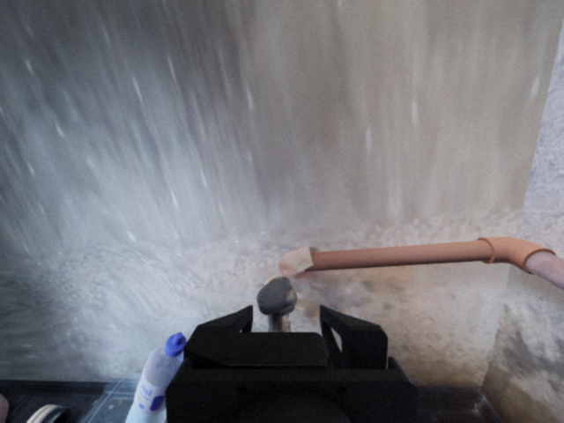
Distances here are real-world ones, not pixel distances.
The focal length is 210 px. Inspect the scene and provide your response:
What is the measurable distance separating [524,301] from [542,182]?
14.9 cm

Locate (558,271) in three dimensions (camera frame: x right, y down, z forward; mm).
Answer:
(263, 57, 201)

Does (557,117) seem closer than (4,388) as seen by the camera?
Yes

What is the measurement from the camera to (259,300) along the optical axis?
0.627 ft

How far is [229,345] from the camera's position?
10.6 centimetres

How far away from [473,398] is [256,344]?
0.47 m

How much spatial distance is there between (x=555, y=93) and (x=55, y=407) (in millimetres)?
850

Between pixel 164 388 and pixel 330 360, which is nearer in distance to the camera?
pixel 330 360

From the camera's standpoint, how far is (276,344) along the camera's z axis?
106 mm

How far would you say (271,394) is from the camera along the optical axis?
0.09 meters

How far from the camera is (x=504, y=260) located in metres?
0.25

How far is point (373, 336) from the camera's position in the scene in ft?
0.37

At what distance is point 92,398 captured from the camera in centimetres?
44.7

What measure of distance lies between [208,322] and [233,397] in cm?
4.6

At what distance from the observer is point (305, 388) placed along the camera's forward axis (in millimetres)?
85

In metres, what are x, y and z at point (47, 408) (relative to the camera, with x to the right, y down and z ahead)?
(-0.423, 0.355, 0.380)

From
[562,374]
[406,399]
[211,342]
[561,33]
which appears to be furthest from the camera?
[562,374]
